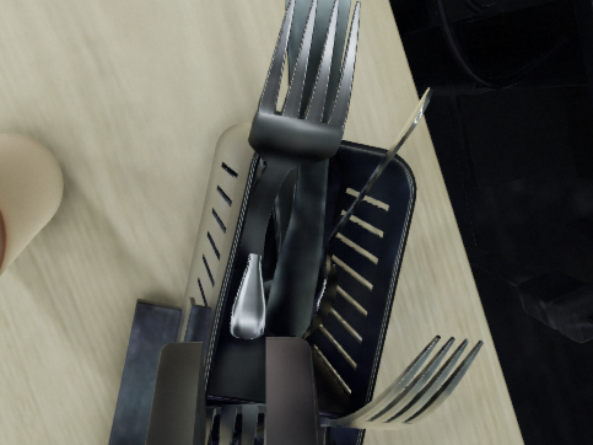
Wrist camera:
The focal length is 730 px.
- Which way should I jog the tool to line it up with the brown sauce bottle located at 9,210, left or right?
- Left.
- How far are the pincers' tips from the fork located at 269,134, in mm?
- 111 mm.
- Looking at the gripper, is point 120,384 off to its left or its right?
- Left.
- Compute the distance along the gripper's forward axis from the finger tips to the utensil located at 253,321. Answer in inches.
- 6.1 in.
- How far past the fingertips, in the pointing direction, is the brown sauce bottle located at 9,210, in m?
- 0.104 m.
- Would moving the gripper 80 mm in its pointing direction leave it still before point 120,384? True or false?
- True.
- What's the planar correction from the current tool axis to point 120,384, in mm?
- 61 mm to the left; 175 mm down.
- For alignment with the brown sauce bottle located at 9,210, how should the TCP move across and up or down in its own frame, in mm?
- 72 mm to the left; 34 mm down.
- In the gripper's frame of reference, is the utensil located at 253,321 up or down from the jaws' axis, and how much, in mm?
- 123 mm down.
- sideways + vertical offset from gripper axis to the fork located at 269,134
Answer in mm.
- 7 mm to the right; 11 mm down.
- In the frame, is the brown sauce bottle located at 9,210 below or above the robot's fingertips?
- Above.
